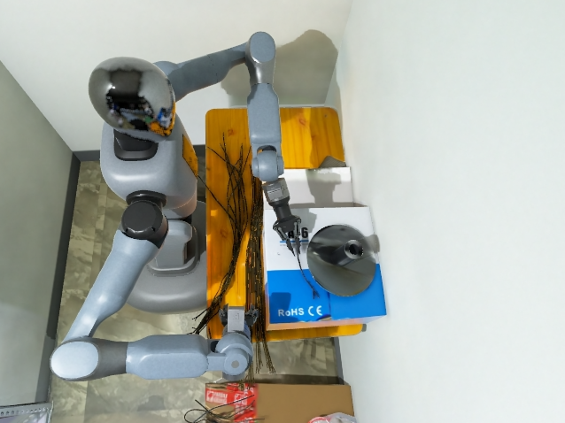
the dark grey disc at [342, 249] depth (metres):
1.28
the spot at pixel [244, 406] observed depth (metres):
1.79
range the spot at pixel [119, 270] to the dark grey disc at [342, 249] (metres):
0.63
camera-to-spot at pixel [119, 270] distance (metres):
1.01
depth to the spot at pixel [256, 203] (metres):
1.70
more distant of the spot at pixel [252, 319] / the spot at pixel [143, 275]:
spot at pixel [143, 275]
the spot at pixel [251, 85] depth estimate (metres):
1.31
